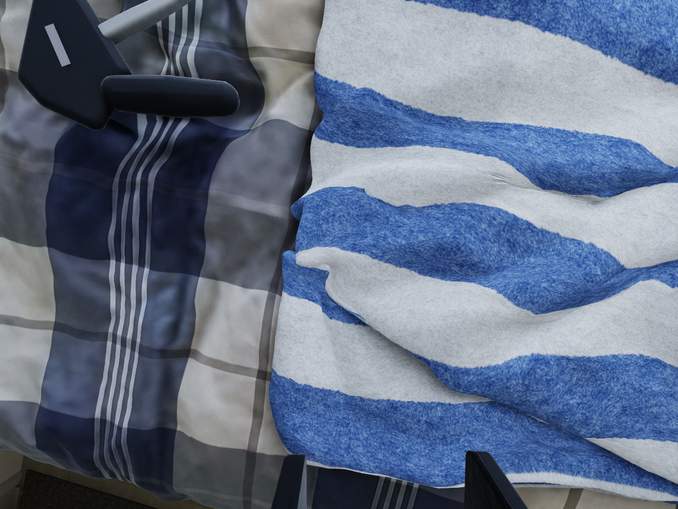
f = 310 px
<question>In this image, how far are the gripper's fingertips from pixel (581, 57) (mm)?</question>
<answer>Pixel (581, 57) is located 294 mm from the end effector's fingertips.</answer>
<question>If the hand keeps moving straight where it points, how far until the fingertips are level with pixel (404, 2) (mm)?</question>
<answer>Pixel (404, 2) lies ahead of the gripper tips, along the gripper axis, by 167 mm.</answer>
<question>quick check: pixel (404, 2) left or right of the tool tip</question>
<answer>In this image, pixel (404, 2) sits on the gripper's right.</answer>
